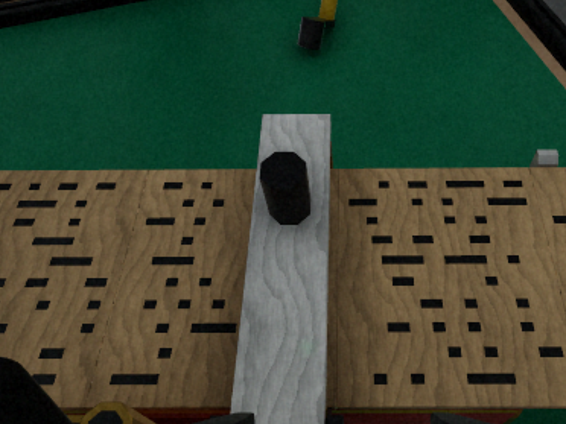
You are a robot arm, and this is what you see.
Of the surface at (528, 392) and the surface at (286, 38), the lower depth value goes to the surface at (528, 392).
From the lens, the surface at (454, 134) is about 17.0 inches away.
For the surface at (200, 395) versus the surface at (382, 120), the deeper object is the surface at (382, 120).
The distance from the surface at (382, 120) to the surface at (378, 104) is 0.8 inches.
